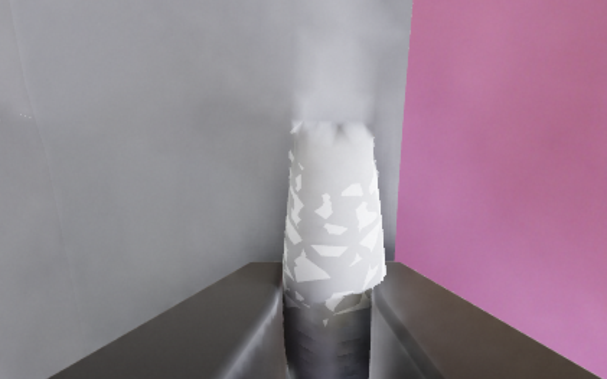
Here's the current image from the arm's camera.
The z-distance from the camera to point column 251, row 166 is 7.2 cm.
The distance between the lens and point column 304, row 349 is 6.2 cm.
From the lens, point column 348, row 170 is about 6.1 cm away.
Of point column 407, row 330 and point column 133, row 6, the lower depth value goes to point column 407, row 330.
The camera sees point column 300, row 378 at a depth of 6.5 cm.
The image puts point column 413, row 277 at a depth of 6.3 cm.
